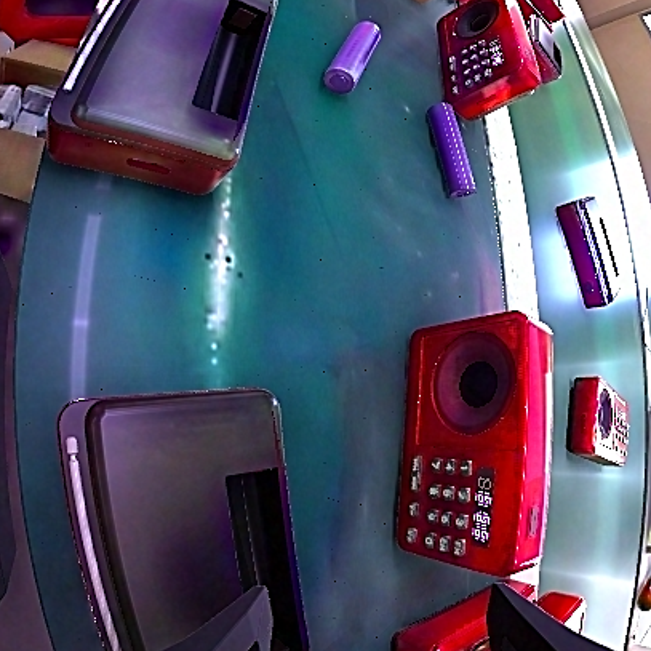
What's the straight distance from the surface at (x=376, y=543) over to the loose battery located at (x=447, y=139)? Estimated: 24.3 cm.
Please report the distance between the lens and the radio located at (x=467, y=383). The radio located at (x=467, y=383) sits about 18.7 cm away.
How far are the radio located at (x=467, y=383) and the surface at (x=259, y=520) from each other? The distance is about 11.0 cm.
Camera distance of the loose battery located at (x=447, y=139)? Approximately 25.4 cm.
